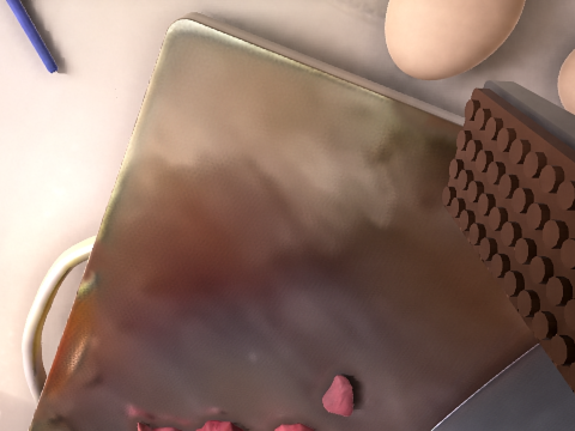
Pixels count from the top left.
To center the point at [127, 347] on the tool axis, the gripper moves 49 mm to the left and 158 mm down.
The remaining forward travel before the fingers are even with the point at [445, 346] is 107 mm.
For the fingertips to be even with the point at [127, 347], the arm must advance 112 mm.
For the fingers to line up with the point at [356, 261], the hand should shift 58 mm to the right.
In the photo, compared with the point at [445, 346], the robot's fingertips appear higher.
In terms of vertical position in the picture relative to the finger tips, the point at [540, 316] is further down.
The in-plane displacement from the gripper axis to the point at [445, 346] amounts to 103 mm to the right and 152 mm down.
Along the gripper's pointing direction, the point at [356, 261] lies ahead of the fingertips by 113 mm.
